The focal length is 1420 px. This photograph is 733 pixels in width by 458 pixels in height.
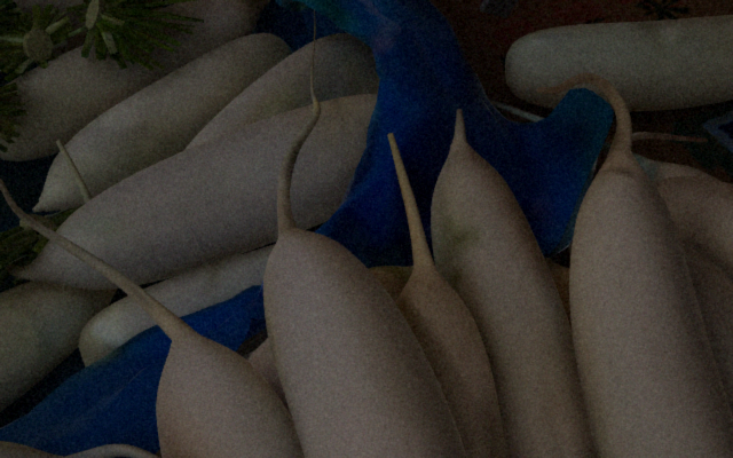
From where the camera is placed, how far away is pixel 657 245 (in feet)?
2.320

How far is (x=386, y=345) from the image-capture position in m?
0.628

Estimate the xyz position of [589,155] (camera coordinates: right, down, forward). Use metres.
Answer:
(0.140, -0.047, 0.898)

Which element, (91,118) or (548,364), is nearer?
(548,364)

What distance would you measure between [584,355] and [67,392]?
0.284 meters

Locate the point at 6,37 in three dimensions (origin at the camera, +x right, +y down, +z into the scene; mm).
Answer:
(-244, -130, 965)

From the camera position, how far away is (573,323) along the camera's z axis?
0.713 metres

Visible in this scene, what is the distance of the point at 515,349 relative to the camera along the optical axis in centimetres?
70.9

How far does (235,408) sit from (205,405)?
0.044 ft

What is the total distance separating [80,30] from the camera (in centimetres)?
97.8

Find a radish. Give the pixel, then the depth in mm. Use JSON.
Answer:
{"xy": [627, 322], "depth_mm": 681}

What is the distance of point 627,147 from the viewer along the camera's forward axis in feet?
2.502

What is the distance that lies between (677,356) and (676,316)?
0.91 inches

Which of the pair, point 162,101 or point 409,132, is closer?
point 409,132

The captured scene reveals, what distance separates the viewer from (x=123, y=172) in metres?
0.935

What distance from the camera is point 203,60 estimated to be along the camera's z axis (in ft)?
3.241

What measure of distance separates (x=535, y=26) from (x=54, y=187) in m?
0.402

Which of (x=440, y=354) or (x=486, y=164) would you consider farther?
(x=486, y=164)
